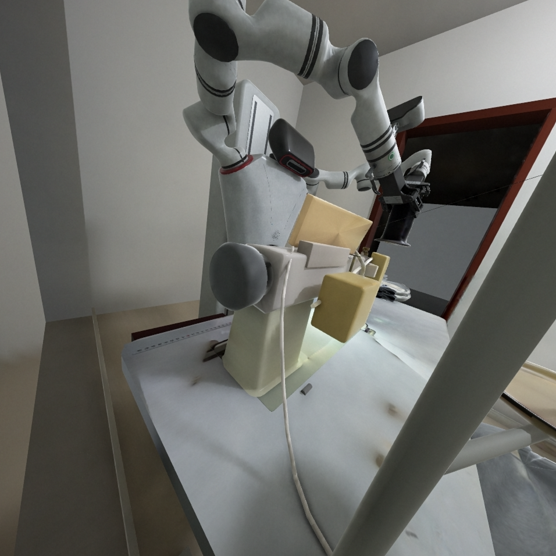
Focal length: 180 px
Q: Which is closest to the camera between the thread stand @ column 530, row 266 and the handwheel @ column 233, row 262?
A: That's the thread stand.
Q: How do point column 193, row 236 and the black thread cone @ column 401, row 231 compare, which is closer to the camera?
A: The black thread cone @ column 401, row 231 is in front.
Q: If I'm looking through this camera, how far away is point column 279, row 17 (mm)?
A: The depth is 245 millimetres.
Q: Check: point column 80, row 485 nearer than 300 millimetres to camera?
A: no
Q: Is it the case that point column 203, row 297 lies farther from the camera than point column 89, row 125?
A: no
